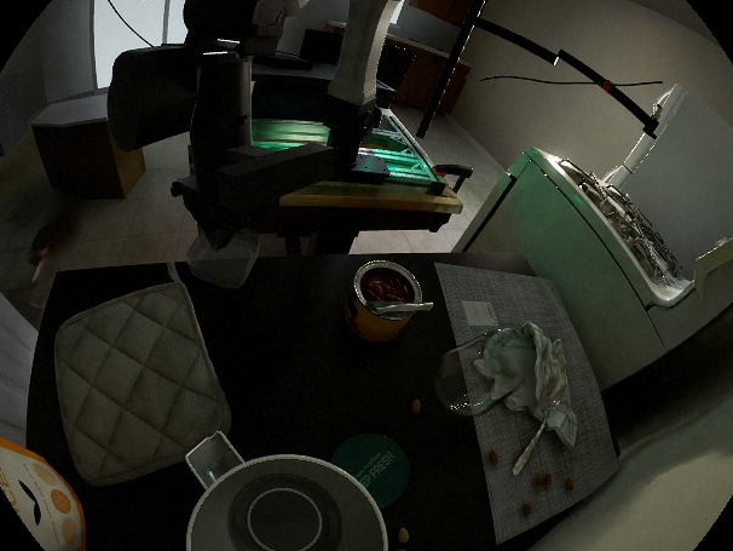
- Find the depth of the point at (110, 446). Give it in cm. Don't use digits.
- eighteen centimetres
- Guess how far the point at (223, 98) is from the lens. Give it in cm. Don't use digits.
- eighteen centimetres
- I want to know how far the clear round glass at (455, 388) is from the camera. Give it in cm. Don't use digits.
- twenty-eight centimetres
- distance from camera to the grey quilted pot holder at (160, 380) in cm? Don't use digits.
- twenty-four centimetres
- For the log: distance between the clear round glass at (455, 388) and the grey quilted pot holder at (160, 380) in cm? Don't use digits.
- thirty-one centimetres
